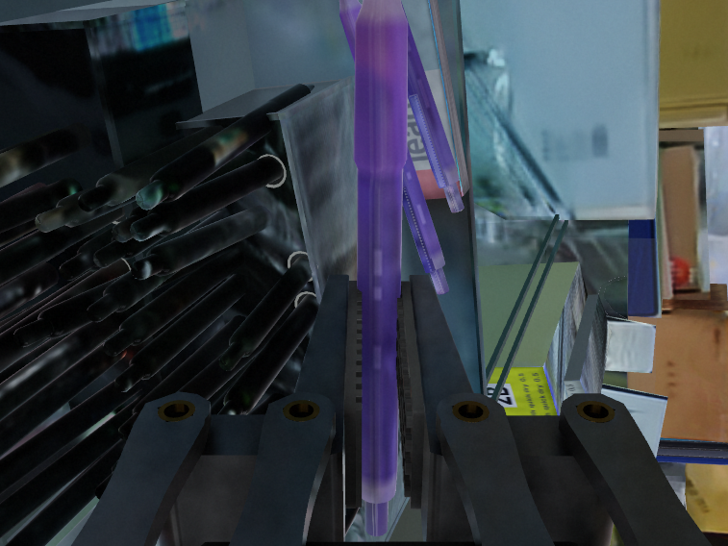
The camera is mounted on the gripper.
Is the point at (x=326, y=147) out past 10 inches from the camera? yes
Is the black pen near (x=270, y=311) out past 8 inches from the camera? yes
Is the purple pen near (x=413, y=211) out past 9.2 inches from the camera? yes
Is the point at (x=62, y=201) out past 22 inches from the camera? no
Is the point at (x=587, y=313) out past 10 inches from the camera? yes
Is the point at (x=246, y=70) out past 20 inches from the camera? no
